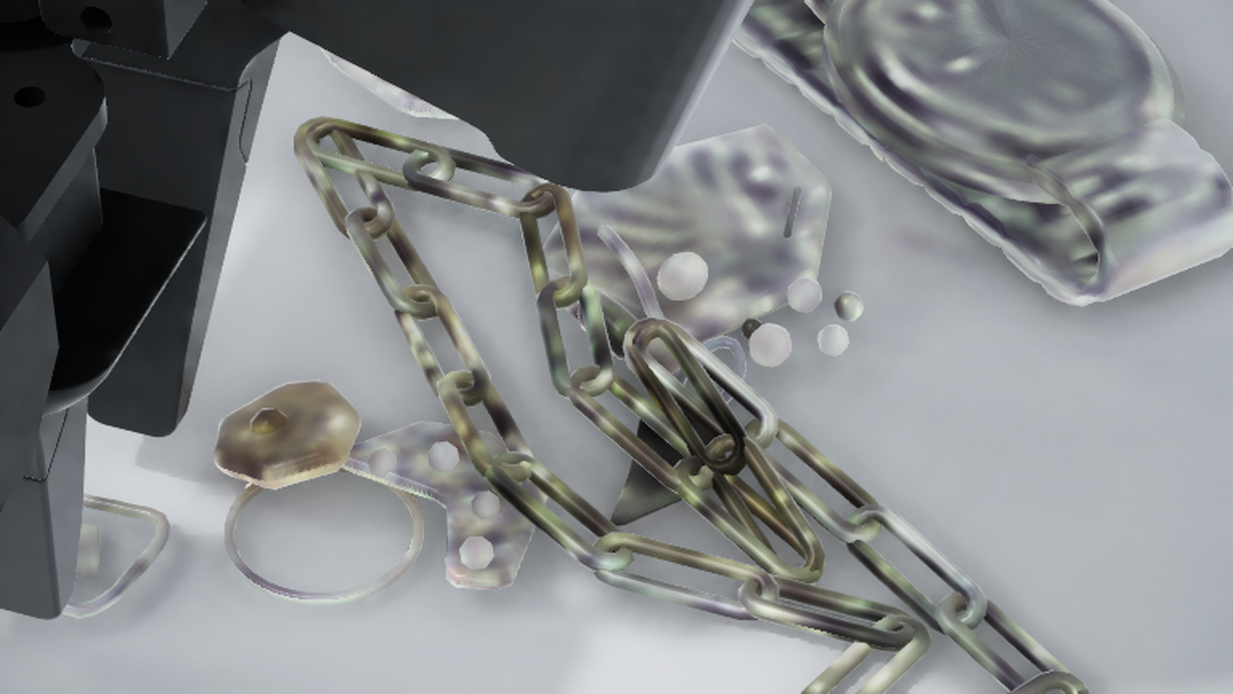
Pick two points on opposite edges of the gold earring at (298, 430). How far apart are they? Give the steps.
True size ≈ 1.7 cm
Opposite edges: (213, 455), (357, 413)
Size in the image = √((357 - 213)² + (455 - 413)²) = 150 px
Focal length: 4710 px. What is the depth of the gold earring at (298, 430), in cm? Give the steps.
Distance from the camera = focal length × true size / size in the image = 4710 × 1.7 / 150 = 53.4 cm
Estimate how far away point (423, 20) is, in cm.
42.6
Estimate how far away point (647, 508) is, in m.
0.535
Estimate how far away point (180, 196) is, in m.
0.511
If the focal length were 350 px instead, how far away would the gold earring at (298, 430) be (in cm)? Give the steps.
Distance from the camera = focal length × true size / size in the image = 350 × 1.7 / 150 = 4.0 cm
